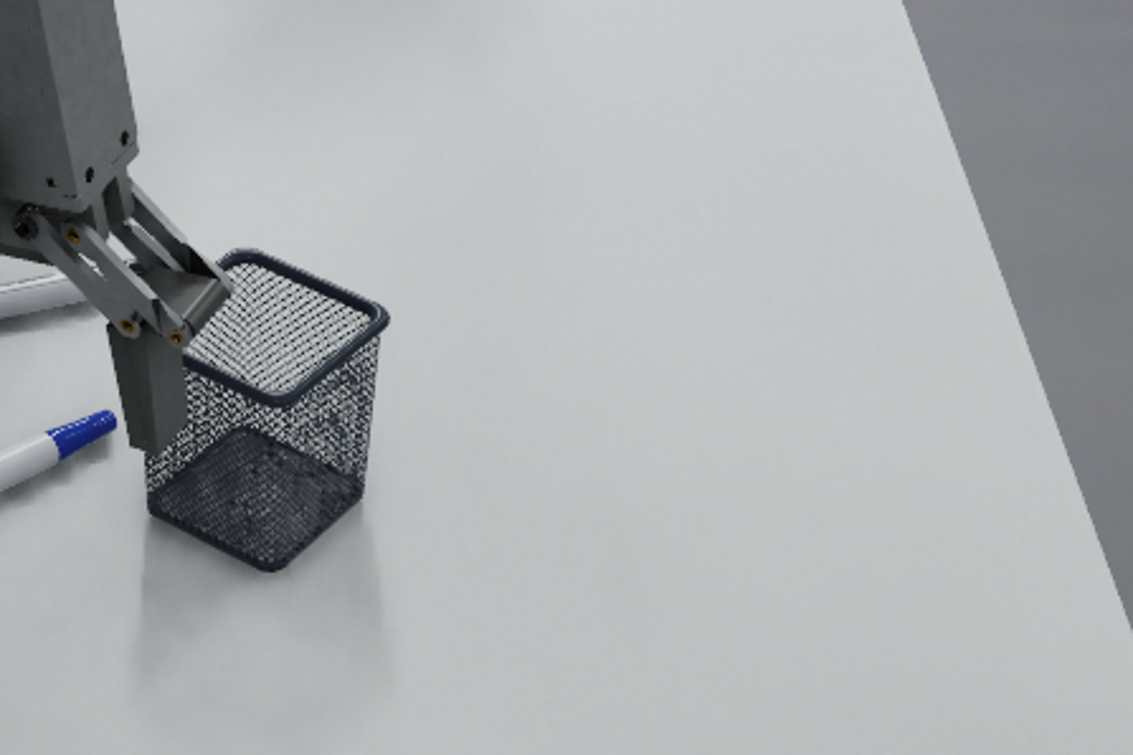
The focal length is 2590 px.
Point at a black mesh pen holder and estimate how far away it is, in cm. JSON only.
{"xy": [287, 507], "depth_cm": 107.7}
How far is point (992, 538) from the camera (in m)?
1.08
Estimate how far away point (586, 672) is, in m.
1.01
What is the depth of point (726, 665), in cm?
101.9
